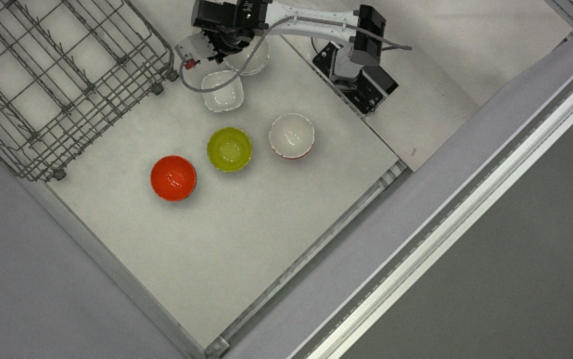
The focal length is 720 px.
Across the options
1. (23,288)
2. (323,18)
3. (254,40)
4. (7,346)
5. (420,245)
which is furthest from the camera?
(254,40)

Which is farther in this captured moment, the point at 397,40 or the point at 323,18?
the point at 397,40

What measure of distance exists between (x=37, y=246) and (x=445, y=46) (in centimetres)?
111.0

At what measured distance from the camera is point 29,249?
146.5 cm

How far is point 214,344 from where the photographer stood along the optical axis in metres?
1.82

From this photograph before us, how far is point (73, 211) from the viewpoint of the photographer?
1.83 meters

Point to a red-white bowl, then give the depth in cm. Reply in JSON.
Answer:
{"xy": [290, 140], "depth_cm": 181.7}

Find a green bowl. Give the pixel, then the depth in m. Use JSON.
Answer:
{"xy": [221, 147], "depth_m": 1.833}

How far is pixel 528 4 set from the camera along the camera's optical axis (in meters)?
1.86

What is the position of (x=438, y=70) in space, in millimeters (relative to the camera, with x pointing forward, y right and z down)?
(1850, 391, -283)

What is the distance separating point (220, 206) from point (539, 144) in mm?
1011

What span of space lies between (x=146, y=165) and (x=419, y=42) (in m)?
0.77

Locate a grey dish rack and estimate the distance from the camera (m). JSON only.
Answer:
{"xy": [153, 88], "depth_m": 1.769}

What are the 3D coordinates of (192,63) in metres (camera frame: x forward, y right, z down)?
(1.508, -0.198, -0.244)

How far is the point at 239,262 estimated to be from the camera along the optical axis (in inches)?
71.58

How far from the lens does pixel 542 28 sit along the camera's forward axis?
185.7cm

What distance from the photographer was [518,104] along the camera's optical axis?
1180mm

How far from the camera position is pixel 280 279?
184.6 cm

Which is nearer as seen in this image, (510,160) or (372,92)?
(510,160)

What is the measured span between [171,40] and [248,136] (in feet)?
1.06

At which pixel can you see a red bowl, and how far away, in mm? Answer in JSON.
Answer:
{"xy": [164, 178], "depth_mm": 1810}
